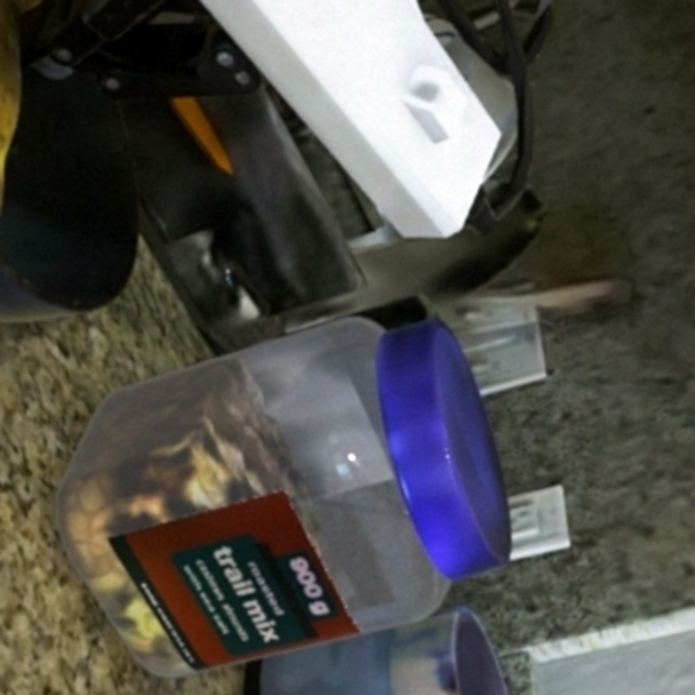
How far away does the clear jar near (282, 549) sit from the point where this was shot? (Unit: mm) 484
How far does the clear jar near (282, 549) sit from the spot at pixel (32, 519)? (Unit: mm) 104
So how far away from us is the spot at pixel (199, 233) in this picture? (Unit: mm) 863
Along the viewing direction, how far away is the spot at pixel (55, 305)? (Unit: mm) 415
distance from camera to the spot at pixel (95, 303)? (Unit: mm) 444
I'm wondering how far the spot at pixel (526, 340) is from the spot at pixel (95, 303). (Unit: mm) 758
